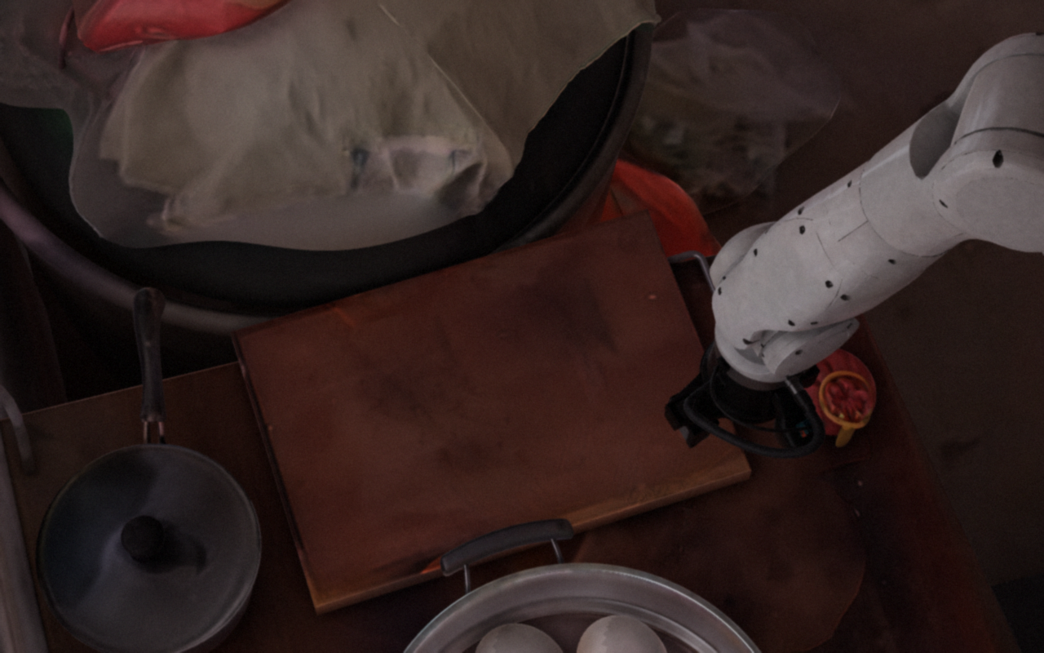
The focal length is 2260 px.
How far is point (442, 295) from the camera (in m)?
2.032
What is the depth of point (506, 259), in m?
2.047
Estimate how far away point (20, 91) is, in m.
1.985
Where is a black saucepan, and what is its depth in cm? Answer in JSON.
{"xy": [146, 331], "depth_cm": 193.3}
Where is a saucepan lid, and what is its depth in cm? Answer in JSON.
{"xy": [193, 557], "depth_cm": 185.2}
